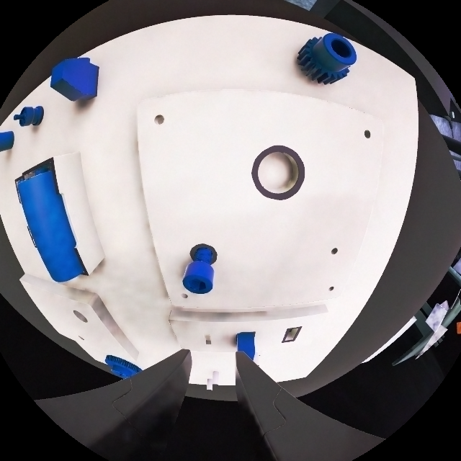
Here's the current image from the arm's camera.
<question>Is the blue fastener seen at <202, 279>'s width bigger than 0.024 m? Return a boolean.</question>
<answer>false</answer>
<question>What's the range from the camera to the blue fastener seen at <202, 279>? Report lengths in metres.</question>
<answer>about 0.066 m</answer>
